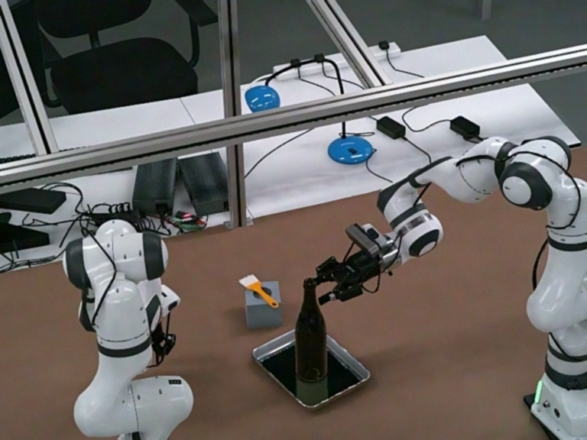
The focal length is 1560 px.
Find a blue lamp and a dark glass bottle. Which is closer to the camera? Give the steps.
Blue lamp: at (257, 97), depth ≈ 454.6 cm
Dark glass bottle: at (311, 349), depth ≈ 386.8 cm
Comparison: 386.8 < 454.6
Closer: dark glass bottle
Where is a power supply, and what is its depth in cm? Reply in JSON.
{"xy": [206, 180], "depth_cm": 456.1}
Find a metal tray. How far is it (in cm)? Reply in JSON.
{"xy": [338, 379], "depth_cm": 394.1}
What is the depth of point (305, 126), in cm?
281.3
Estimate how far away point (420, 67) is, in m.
5.129
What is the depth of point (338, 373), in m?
3.957
